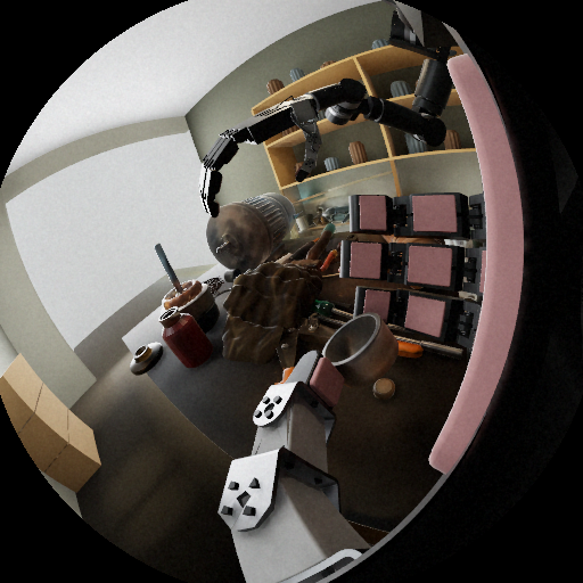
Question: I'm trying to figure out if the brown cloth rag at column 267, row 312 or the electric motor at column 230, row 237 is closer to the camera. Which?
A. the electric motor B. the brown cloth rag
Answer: B

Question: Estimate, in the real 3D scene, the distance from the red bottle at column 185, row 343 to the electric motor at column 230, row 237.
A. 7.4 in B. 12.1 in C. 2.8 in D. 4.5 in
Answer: B

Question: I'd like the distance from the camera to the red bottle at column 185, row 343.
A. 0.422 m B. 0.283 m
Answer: B

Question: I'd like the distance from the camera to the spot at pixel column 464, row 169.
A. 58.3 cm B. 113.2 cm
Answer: B

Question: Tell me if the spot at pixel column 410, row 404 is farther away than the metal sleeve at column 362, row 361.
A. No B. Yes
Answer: B

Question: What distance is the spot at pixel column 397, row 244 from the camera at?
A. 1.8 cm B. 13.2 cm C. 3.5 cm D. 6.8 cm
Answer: B

